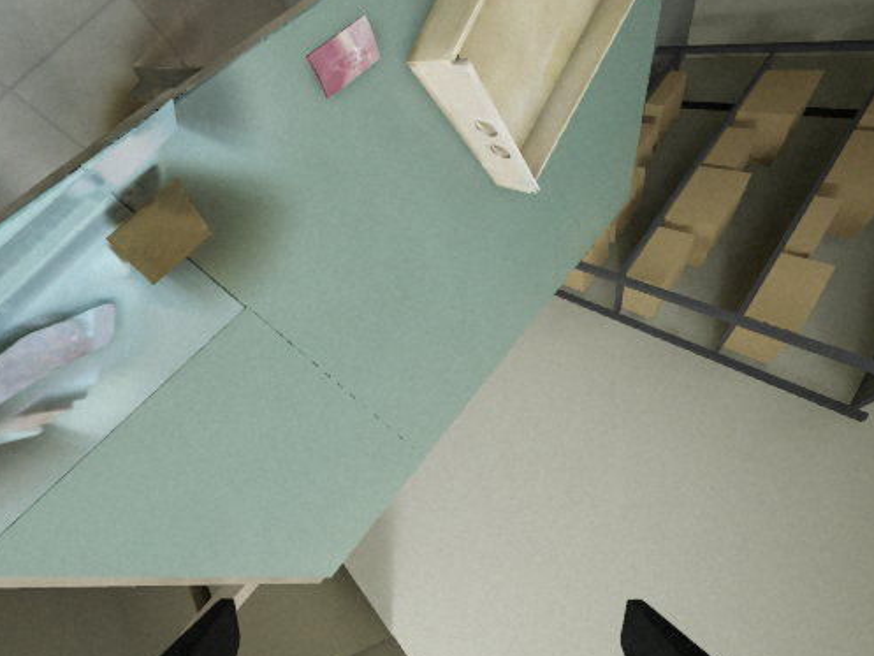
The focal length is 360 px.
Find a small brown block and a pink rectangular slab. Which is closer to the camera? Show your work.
Small brown block: pixel (152, 234), depth ≈ 25.7 cm
Pink rectangular slab: pixel (342, 62), depth ≈ 29.3 cm
Depths: 25.7 < 29.3
Closer to the camera: small brown block
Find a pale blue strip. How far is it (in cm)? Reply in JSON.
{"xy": [62, 218], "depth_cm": 22.2}
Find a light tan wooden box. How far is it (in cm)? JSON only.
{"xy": [507, 102], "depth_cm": 44.6}
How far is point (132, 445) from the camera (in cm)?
31.3
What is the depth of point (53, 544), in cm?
30.1
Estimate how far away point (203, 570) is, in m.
0.437
